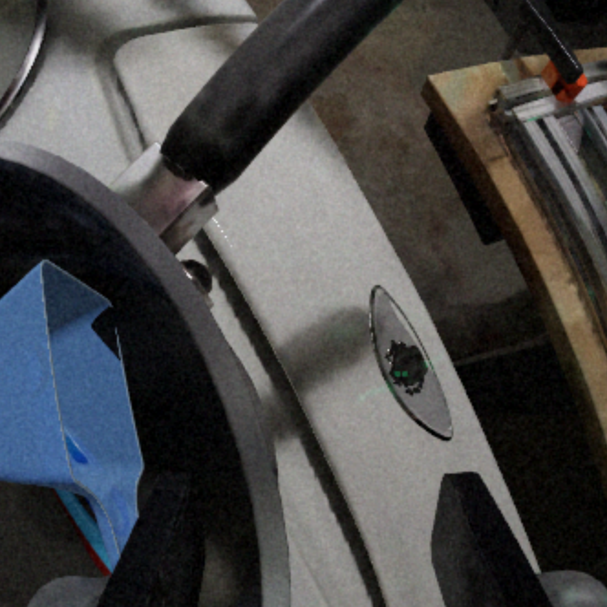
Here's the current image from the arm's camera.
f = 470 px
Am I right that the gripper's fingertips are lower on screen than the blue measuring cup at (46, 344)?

Yes.

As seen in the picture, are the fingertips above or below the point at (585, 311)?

Below.

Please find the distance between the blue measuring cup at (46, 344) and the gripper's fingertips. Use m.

0.098 m.

